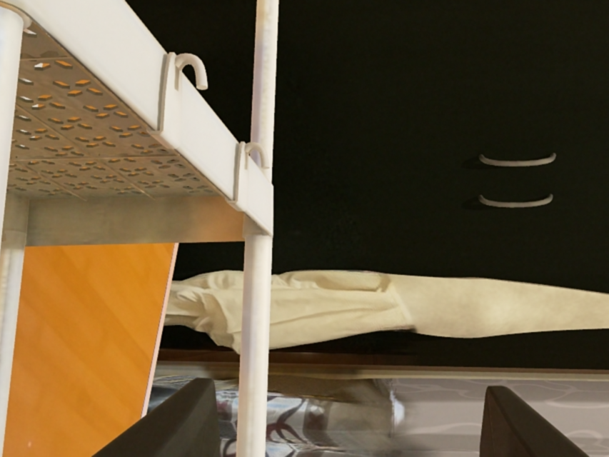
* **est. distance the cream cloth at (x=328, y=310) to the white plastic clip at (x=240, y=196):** 1.30 m.
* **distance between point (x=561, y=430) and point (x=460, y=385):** 0.26 m.
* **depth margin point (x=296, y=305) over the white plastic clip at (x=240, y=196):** 1.28 m.
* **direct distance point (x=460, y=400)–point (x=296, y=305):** 0.45 m.
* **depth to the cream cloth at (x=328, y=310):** 1.67 m.
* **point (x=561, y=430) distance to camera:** 1.70 m.
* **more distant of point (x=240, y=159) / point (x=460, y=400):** Point (x=460, y=400).
